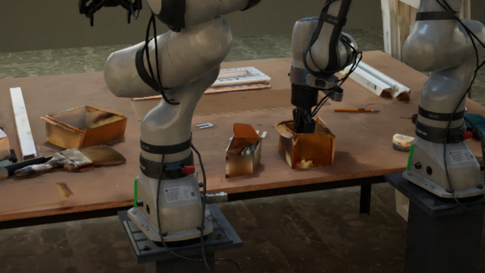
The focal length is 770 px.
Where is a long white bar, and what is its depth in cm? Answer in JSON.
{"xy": [24, 136], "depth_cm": 228.1}
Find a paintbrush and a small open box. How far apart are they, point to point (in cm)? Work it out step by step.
Paintbrush: at (89, 159), depth ≈ 212.2 cm
Small open box: at (58, 129), depth ≈ 224.0 cm
Offset across the image ≈ 13.9 cm
Depth offset = 224.0 - 212.2 = 11.8 cm
Straight-line distance = √(offset across the image² + depth offset²) = √(13.9² + 11.8²) = 18.2 cm
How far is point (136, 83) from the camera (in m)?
1.577
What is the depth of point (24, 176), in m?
2.050
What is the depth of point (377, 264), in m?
3.168
